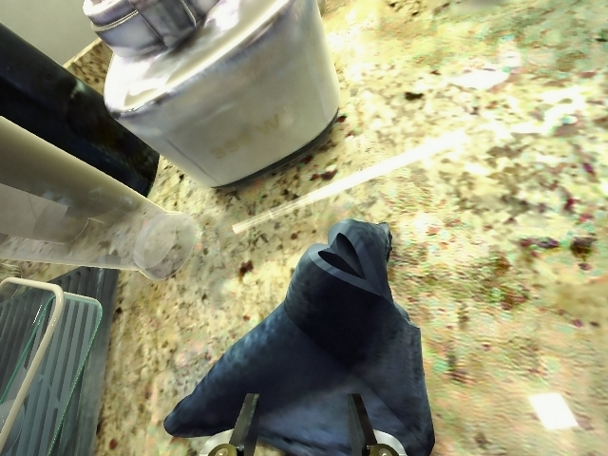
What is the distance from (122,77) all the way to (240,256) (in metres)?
0.186

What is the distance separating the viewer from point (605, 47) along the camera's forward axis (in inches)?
7.14

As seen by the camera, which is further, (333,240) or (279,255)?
(279,255)

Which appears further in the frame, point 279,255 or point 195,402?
point 279,255

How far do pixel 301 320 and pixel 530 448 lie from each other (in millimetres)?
143

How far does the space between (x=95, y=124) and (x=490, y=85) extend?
447 millimetres

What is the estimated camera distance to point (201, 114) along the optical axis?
0.170 meters

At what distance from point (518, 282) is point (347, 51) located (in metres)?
0.316

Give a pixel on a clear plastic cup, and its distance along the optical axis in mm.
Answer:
(80, 211), 171 mm

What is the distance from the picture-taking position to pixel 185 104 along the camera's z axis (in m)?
0.161

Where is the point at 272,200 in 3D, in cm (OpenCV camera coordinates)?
(-3.6, -3.0, 25.0)

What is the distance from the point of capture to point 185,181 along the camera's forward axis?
0.319 meters

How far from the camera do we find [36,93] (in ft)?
0.780

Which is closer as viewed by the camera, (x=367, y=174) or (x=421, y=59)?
(x=367, y=174)

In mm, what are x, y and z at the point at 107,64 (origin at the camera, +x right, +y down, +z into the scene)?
(-346, -289, 392)

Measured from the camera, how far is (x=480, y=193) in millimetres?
177

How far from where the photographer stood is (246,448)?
0.328 ft

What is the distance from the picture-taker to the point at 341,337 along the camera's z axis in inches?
5.36
